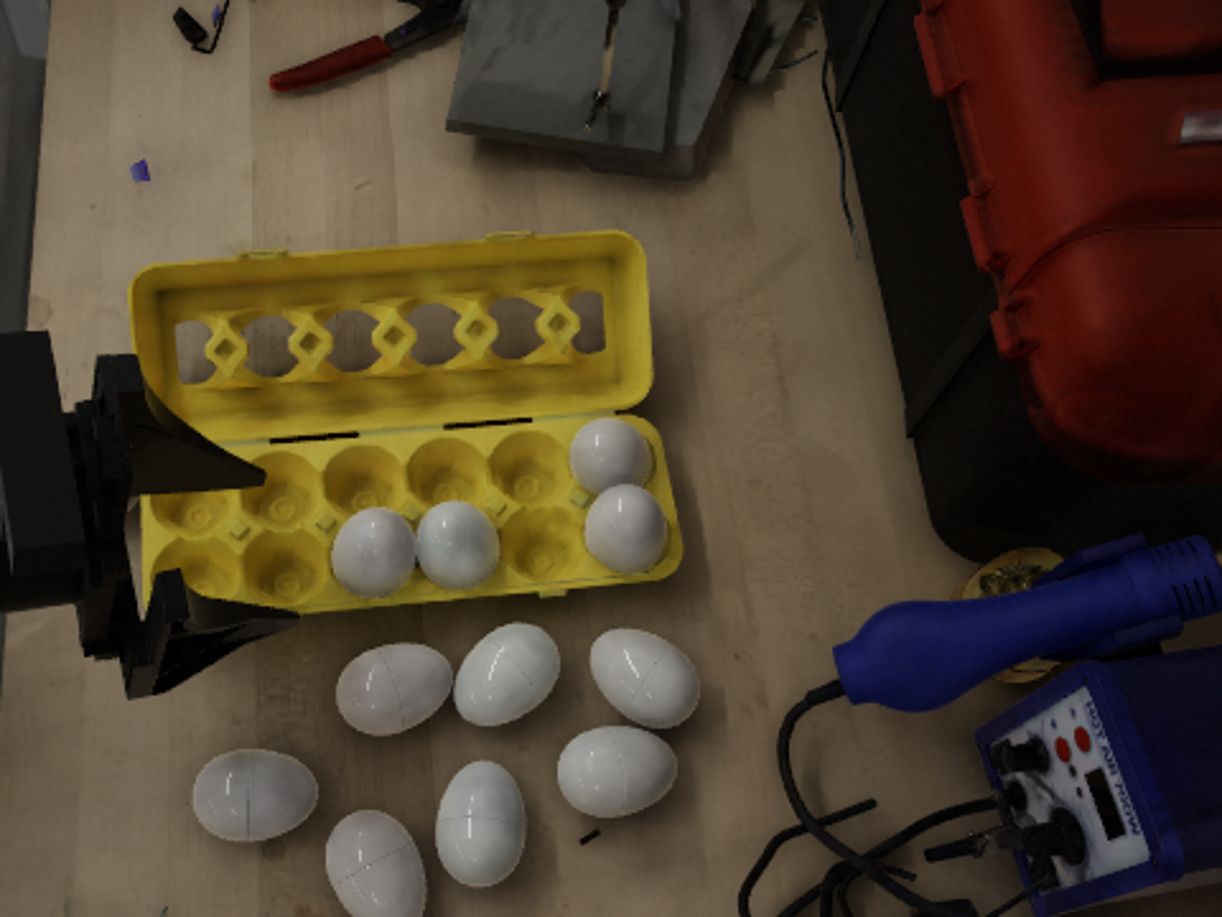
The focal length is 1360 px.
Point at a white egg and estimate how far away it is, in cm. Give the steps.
Position in the image: (385, 548)
Opposite edges: (374, 507), (374, 598)
Apparent span = 598 - 507 = 91 px
True span ≈ 5.0 cm
Depth = focal length × true span / apparent span = 1360 × 5.0 / 91 = 74.7 cm
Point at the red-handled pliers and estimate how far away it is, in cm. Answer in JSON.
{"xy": [342, 59], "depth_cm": 91.1}
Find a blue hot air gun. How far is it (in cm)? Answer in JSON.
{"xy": [1187, 579], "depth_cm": 63.4}
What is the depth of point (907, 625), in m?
0.680
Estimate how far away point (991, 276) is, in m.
0.703
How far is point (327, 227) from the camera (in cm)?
86.7
